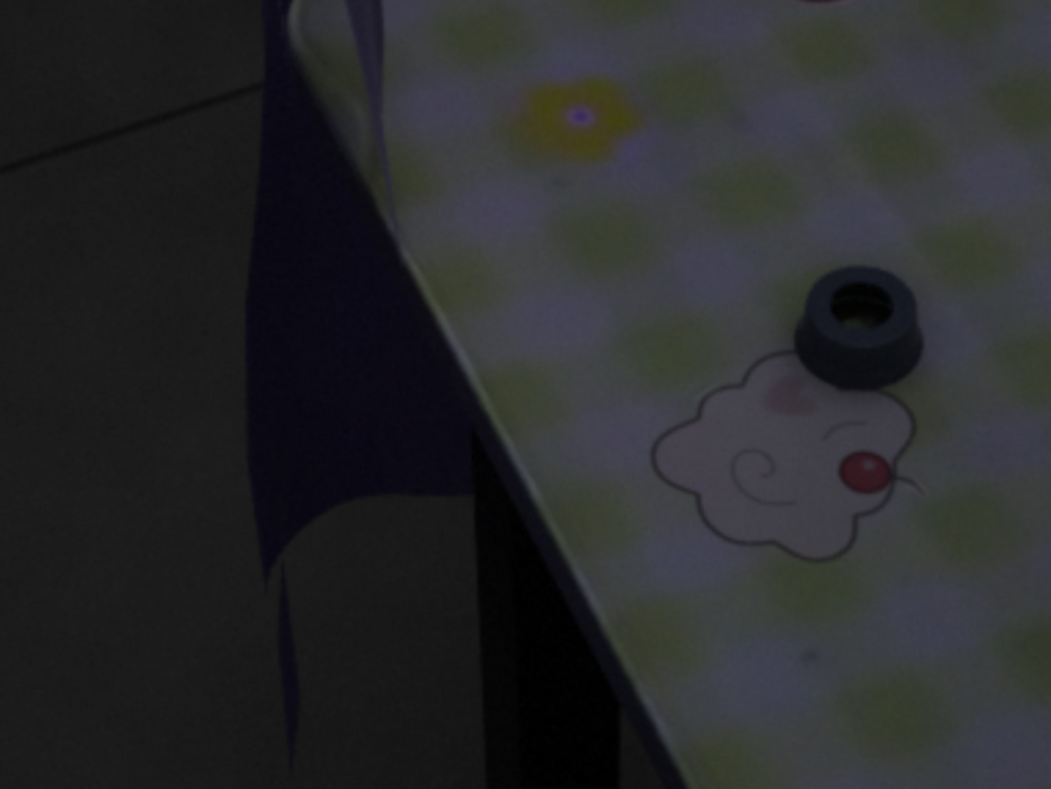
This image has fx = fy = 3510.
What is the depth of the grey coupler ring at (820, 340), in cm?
101.9
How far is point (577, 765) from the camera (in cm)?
130.3
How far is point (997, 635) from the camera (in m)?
0.911
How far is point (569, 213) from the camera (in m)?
1.007
